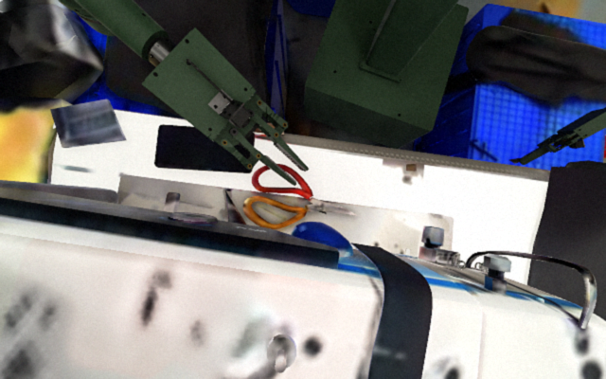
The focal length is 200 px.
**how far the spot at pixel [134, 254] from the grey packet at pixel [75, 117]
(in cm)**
40.5 centimetres

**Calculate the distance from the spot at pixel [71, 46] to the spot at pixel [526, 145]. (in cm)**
151.0 centimetres

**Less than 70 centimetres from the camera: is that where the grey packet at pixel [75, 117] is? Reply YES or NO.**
YES

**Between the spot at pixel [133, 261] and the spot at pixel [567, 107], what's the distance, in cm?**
137.7 centimetres

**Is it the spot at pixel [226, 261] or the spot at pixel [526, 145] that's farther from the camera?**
the spot at pixel [526, 145]

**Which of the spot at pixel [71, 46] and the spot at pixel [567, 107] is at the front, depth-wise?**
the spot at pixel [71, 46]

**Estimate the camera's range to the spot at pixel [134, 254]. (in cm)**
12.3 centimetres

